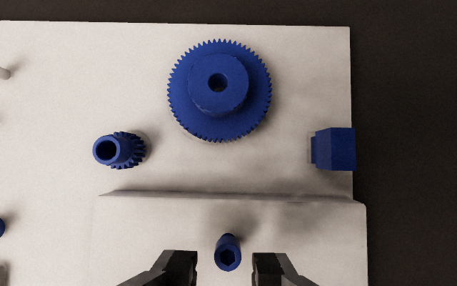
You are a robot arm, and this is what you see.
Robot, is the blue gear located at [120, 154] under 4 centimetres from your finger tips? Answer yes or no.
No.
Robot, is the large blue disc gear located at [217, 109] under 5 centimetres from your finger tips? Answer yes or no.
No.
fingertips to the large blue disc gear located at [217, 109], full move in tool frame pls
Left by 0.4 centimetres, up by 7.5 centimetres and forward by 0.7 centimetres.
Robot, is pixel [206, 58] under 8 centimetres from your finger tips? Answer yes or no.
No.
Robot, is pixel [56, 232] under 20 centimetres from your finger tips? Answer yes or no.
Yes.
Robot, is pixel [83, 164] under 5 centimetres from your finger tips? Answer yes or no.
No.
